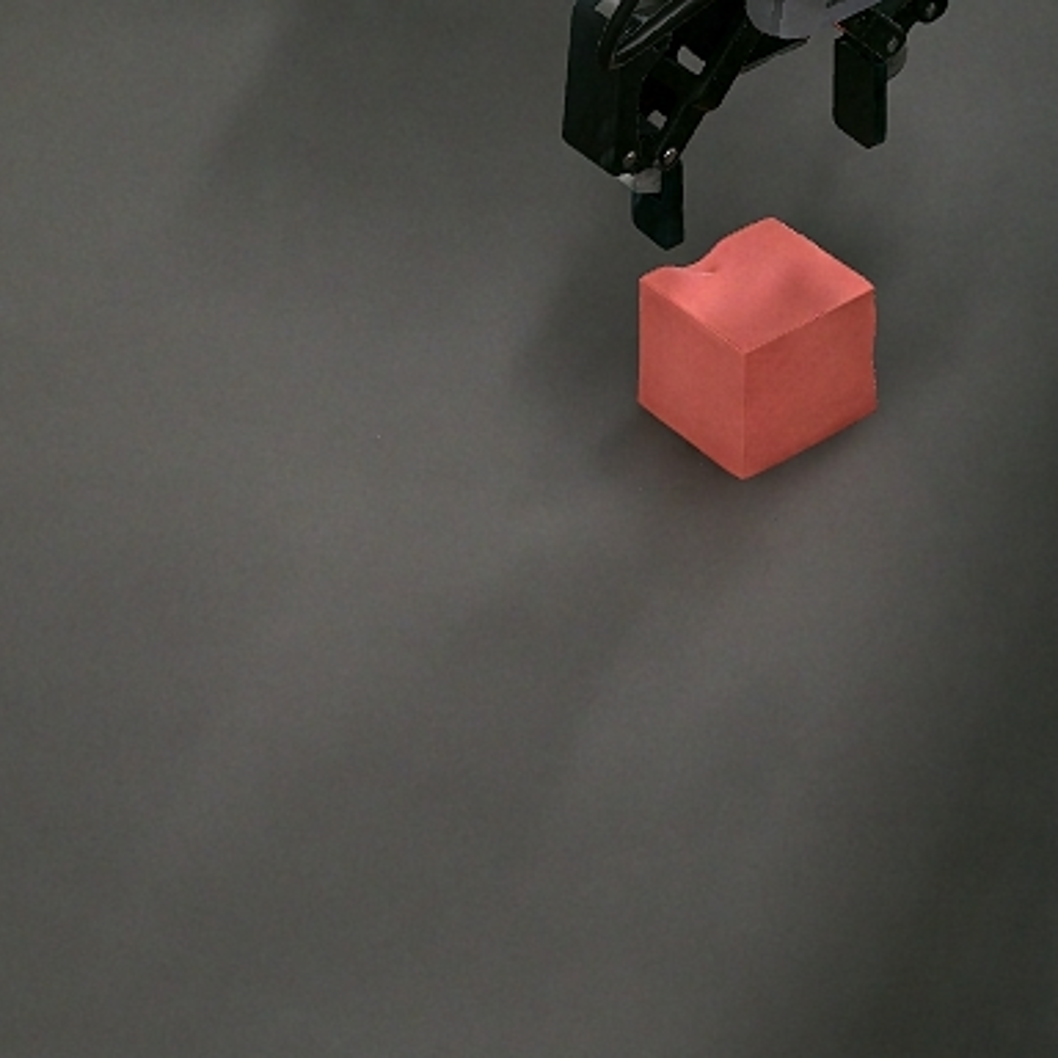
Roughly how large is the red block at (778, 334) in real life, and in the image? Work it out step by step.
Real size: about 9.9 cm
Edge pixels: (640, 404), (872, 288)
Size in pixels = sqrt((872 - 640)^2 + (404 - 288)^2) = 259 px
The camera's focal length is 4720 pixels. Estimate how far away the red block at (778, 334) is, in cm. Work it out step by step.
Depth = focal length * real size / size in pixels = 4720 * 9.9 / 259 = 180.4 cm
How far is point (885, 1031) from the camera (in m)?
1.485
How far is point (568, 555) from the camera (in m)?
1.670
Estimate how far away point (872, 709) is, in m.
1.599
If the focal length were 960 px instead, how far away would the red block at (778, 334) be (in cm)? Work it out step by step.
Depth = focal length * real size / size in pixels = 960 * 9.9 / 259 = 36.7 cm
